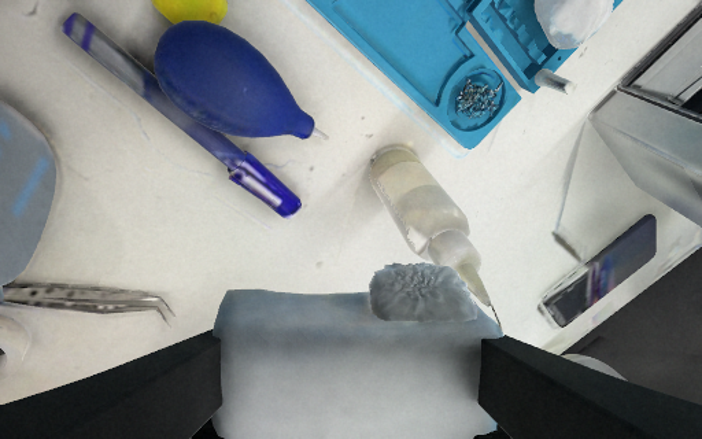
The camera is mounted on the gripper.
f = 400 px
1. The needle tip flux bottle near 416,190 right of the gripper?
yes
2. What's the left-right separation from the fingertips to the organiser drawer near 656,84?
7.5 inches to the right
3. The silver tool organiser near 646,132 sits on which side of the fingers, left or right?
right
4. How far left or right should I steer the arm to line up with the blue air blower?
2.2 inches to the left
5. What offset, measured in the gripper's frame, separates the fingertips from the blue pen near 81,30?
4.2 inches to the left, 2.7 inches up, 4.4 inches forward
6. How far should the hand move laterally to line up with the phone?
9.2 inches to the right
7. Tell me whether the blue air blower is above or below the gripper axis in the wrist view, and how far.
1.9 inches up
